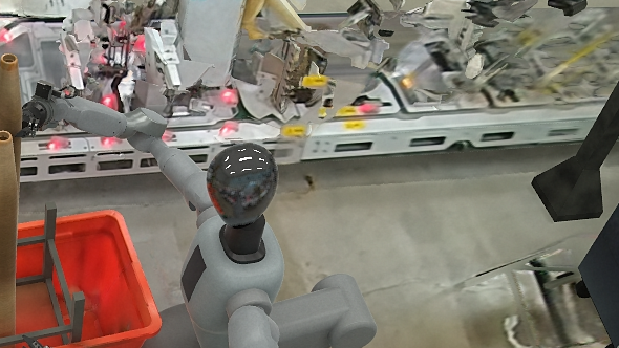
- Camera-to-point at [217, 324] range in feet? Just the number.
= 8.3
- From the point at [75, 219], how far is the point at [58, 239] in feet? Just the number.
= 0.3
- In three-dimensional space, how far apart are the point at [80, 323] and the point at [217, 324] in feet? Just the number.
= 1.2
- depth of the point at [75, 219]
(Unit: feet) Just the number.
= 9.5
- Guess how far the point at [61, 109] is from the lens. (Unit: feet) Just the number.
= 8.4
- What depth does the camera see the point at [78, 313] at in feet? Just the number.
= 8.4
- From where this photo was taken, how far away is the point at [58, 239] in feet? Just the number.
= 9.6
